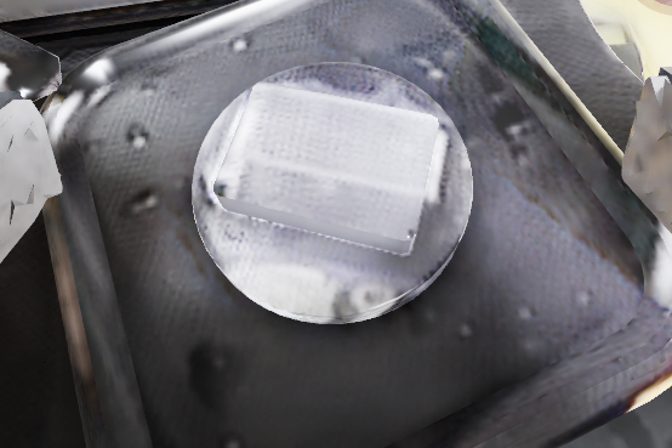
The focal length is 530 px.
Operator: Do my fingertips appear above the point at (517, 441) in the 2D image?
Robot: Yep
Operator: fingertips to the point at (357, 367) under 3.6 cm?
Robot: Nope
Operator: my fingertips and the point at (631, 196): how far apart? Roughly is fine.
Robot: 0.08 m
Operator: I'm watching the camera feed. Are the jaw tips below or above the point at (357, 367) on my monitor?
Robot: Above
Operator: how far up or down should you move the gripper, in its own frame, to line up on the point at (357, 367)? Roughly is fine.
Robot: Down by 0.06 m
